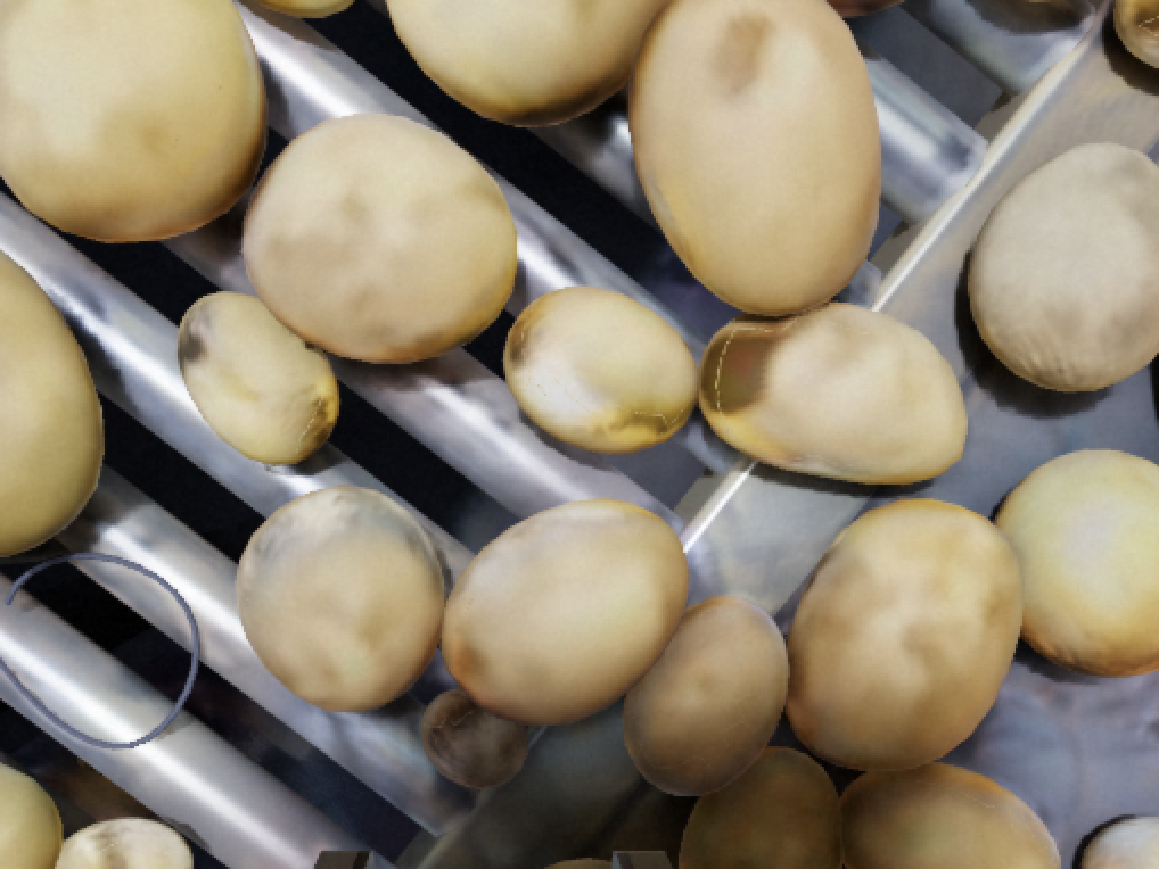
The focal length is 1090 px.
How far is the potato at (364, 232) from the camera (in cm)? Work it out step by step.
Physical size ≈ 4.6 cm
Edges: (257, 184), (507, 298)
Size in the image = √((507 − 257)² + (298 − 184)²) = 275 px
Depth = focal length × physical size ÷ size in the image = 1090 × 4.6 ÷ 275 = 18.2 cm
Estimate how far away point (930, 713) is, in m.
0.18
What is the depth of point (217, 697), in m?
0.70
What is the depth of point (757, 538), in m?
0.21
